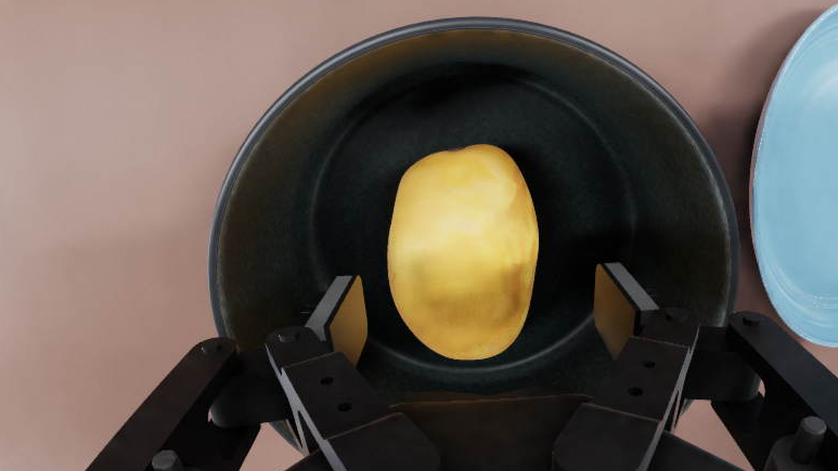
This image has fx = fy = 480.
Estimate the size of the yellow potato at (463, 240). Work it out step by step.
Real size: about 8.5 cm
Opposite edges: (463, 146), (463, 359)
Size in pixels = 359 - 146 = 213 px
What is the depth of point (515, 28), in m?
0.115
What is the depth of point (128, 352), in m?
0.243
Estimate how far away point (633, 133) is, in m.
0.173
